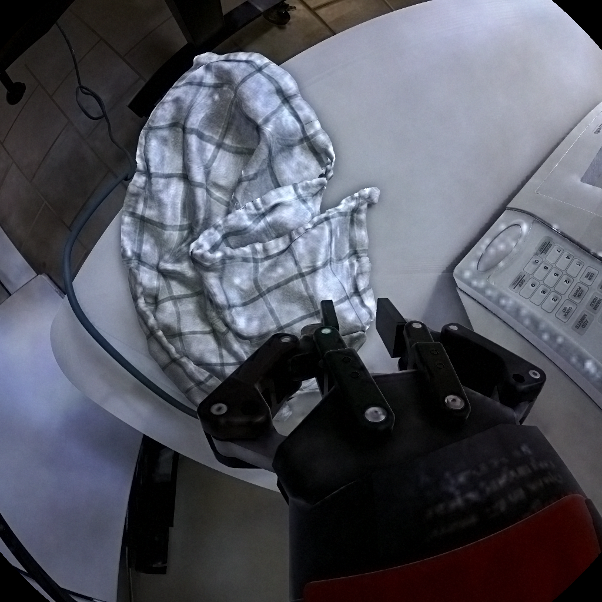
camera range to the cable located at (x=79, y=311): 7.4 inches.
the point at (x=433, y=79) camera range: 6.3 inches.
the point at (x=414, y=251) camera range: 9.3 inches.
shallower of the point at (x=588, y=364) and the point at (x=564, y=264): The point at (x=588, y=364).
est. distance the cable located at (x=79, y=311) to the point at (x=564, y=264): 16.1 inches.
distance camera to the point at (x=526, y=96): 6.6 inches.
